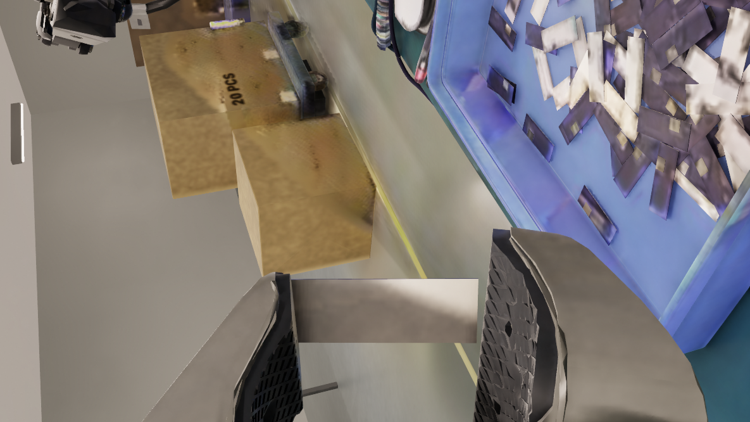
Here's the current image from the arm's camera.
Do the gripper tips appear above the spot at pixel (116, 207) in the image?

no

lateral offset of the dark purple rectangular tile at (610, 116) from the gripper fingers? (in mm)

109 to the right

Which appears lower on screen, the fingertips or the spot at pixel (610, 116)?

the fingertips

